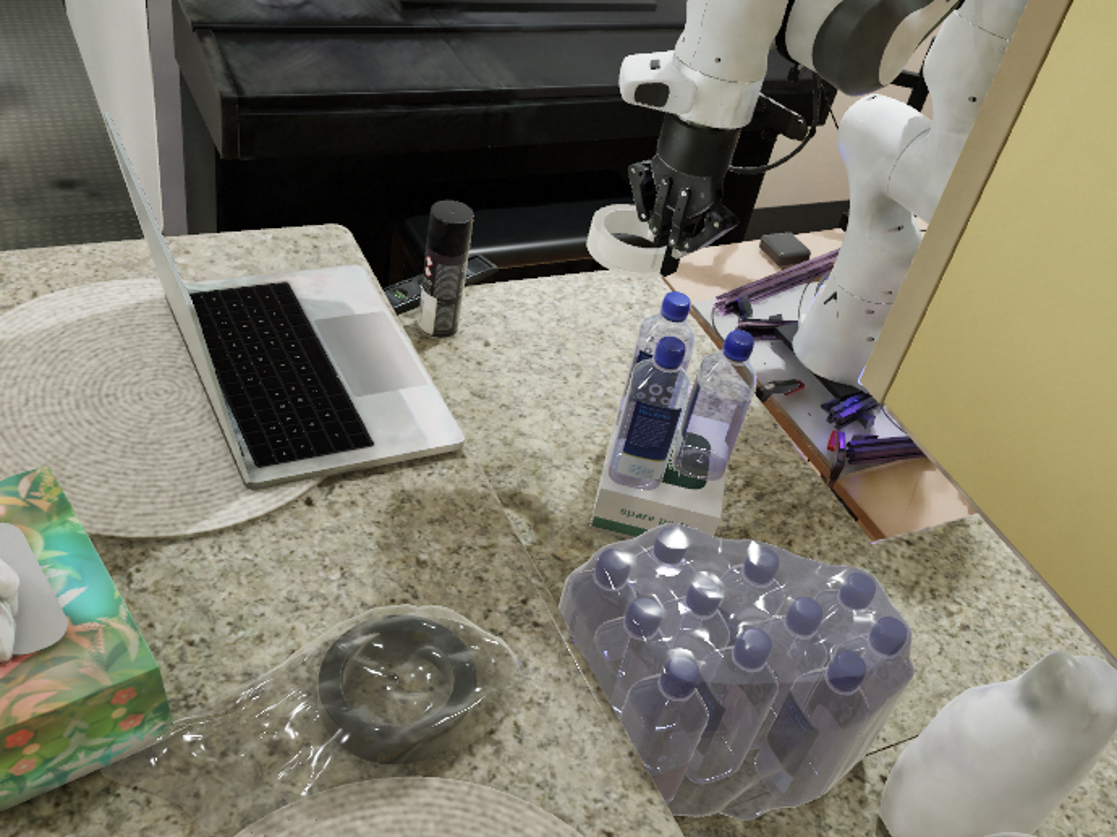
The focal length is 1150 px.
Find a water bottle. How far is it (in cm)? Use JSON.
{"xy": [662, 418], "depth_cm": 118.0}
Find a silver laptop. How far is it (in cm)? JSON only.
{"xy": [342, 395], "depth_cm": 116.9}
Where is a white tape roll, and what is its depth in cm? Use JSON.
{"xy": [614, 248], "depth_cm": 118.9}
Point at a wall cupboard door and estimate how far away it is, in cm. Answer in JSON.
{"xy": [960, 195], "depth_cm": 50.0}
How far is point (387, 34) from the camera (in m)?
2.290
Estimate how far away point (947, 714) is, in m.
1.016
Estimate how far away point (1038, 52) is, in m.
0.452
